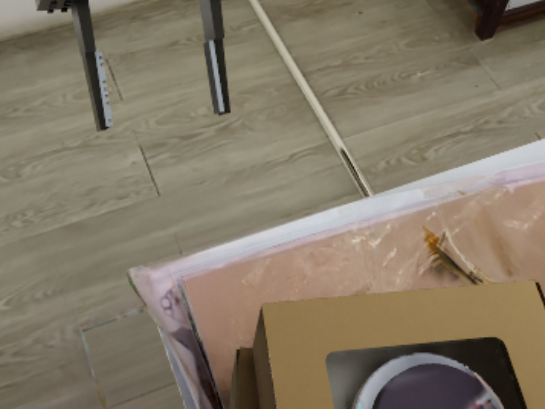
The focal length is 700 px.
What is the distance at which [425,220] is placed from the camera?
605mm

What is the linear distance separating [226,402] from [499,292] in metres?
0.21

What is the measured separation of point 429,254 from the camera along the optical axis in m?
0.59

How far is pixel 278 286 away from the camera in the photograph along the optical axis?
564 millimetres

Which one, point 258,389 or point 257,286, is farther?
point 257,286

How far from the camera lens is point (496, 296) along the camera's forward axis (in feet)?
1.34

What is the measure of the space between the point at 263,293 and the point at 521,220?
9.04 inches

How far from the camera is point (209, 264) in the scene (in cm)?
60.0

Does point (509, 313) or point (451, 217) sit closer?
point (509, 313)

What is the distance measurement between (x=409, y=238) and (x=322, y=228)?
79 millimetres

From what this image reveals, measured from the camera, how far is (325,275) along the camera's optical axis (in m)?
0.57

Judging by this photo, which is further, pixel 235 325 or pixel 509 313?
pixel 235 325

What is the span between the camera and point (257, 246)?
0.62 metres

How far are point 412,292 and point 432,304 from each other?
0.01m

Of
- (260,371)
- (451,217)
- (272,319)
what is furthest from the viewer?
(451,217)

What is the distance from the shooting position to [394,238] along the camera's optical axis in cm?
59.4

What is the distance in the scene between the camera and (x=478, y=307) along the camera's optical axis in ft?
1.33

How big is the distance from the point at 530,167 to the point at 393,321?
0.34 m

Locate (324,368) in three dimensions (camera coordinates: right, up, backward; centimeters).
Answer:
(2.6, -8.5, -37.8)

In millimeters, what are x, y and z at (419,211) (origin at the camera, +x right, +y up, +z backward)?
(124, -5, -609)

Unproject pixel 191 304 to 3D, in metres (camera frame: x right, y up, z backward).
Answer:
(-0.064, -0.078, -0.550)

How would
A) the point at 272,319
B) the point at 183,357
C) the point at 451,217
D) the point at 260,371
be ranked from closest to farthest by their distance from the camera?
the point at 272,319
the point at 260,371
the point at 183,357
the point at 451,217

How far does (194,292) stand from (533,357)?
258 mm
